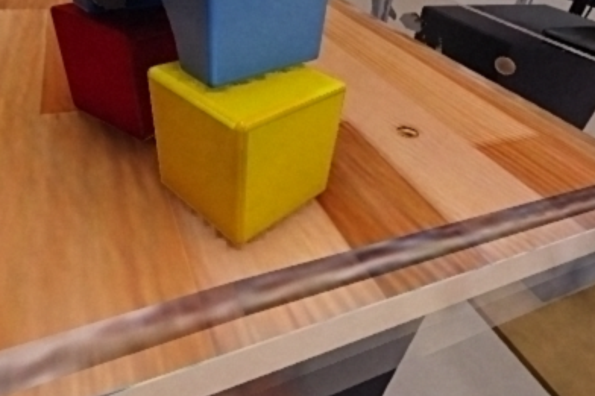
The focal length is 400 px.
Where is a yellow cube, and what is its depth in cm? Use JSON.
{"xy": [242, 131], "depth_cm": 6.5}
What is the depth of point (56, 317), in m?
0.07
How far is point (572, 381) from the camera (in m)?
0.46
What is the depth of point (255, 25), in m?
0.07
